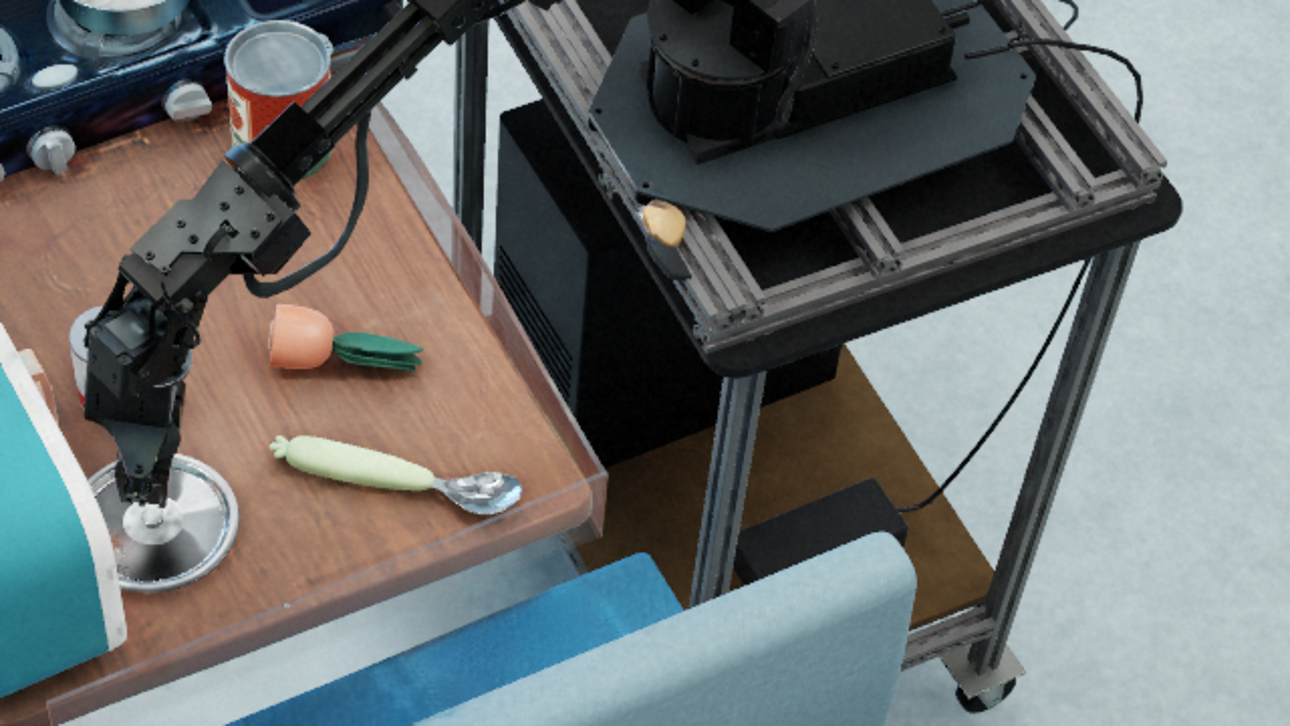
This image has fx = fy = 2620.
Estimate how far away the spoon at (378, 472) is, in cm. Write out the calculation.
True size: about 14.9 cm
Endpoints: (274, 452), (519, 499)
Size in pixels = sqrt((519 - 274)^2 + (499 - 452)^2) = 249 px
Distance = focal length * true size / size in pixels = 2620 * 14.9 / 249 = 156.8 cm
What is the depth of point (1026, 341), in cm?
255.4
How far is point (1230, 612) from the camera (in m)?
2.38
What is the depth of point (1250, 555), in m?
2.42
